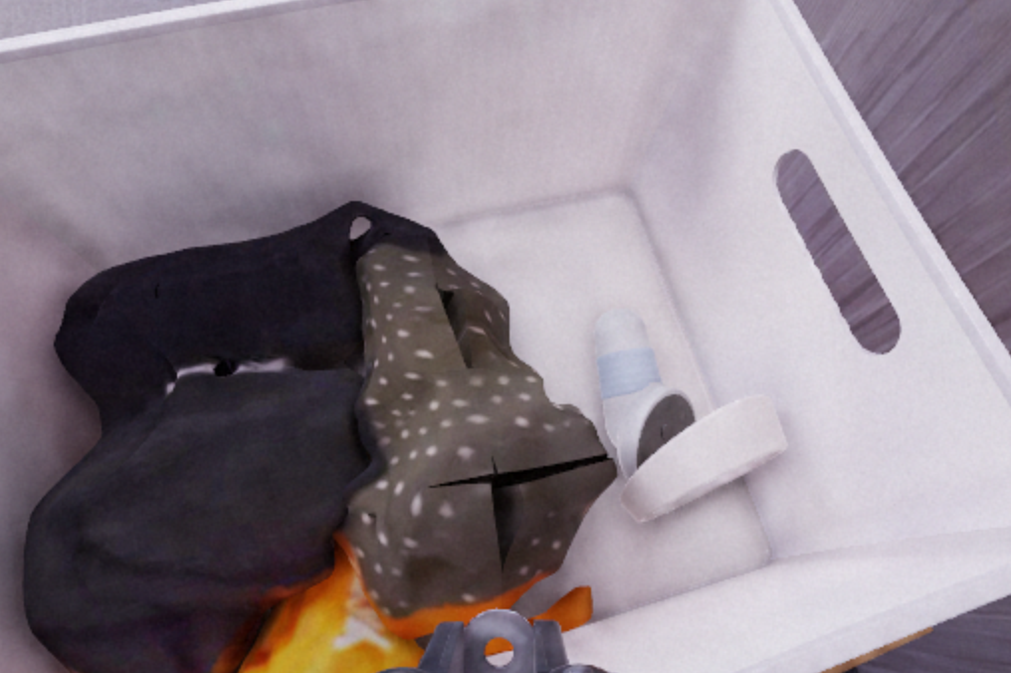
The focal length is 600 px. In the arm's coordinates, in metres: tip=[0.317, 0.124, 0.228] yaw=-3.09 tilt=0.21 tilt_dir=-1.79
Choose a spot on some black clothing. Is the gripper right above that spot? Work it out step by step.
Black clothing: pixel (164, 544)
Going straight down, the gripper lands at: (492, 620)
Gap right in the picture ≈ -0.131 m
Gap up in the picture ≈ 0.032 m
Picture right, in the arm's axes = (cos(yaw), sin(yaw)) = (cos(-3.09), sin(-3.09)) = (-0.999, -0.052)
Picture up, in the arm's axes = (-sin(yaw), cos(yaw)) = (0.052, -0.999)
Move = gap right × picture right + gap up × picture up = -0.131 × (-0.999, -0.052) + 0.032 × (0.052, -0.999) = (0.133, -0.025) m
Goal = tip + move = (0.317, 0.124) + (0.133, -0.025) = (0.450, 0.099) m
Distance to move = √(0.133² + (-0.025)²) = 0.135 m
Lined up (within 0.02 m)? 0.135 ≥ 0.02, so no
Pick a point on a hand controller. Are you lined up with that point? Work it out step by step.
Hand controller: pixel (643, 419)
Going straight down, the gripper lands at: (492, 620)
Gap right in the picture ≈ 0.079 m
Gap up in the picture ≈ 0.099 m
Picture right, in the arm's axes = (cos(yaw), sin(yaw)) = (cos(-3.09), sin(-3.09)) = (-0.999, -0.052)
Picture up, in the arm's axes = (-sin(yaw), cos(yaw)) = (0.052, -0.999)
Move = gap right × picture right + gap up × picture up = 0.079 × (-0.999, -0.052) + 0.099 × (0.052, -0.999) = (-0.074, -0.103) m
Goal = tip + move = (0.317, 0.124) + (-0.074, -0.103) = (0.243, 0.021) m
Distance to move = √((-0.074)² + (-0.103)²) = 0.127 m
Lined up (within 0.02 m)? 0.127 ≥ 0.02, so no
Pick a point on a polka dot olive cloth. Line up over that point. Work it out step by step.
Polka dot olive cloth: pixel (464, 401)
Going straight down, the gripper lands at: (492, 620)
Gap right in the picture ≈ -0.013 m
Gap up in the picture ≈ 0.092 m
Picture right, in the arm's axes = (cos(yaw), sin(yaw)) = (cos(-3.09), sin(-3.09)) = (-0.999, -0.052)
Picture up, in the arm's axes = (-sin(yaw), cos(yaw)) = (0.052, -0.999)
Move = gap right × picture right + gap up × picture up = -0.013 × (-0.999, -0.052) + 0.092 × (0.052, -0.999) = (0.018, -0.091) m
Goal = tip + move = (0.317, 0.124) + (0.018, -0.091) = (0.335, 0.033) m
Distance to move = √(0.018² + (-0.091)²) = 0.093 m
Lined up already (within 0.02 m)? 0.093 ≥ 0.02, so no
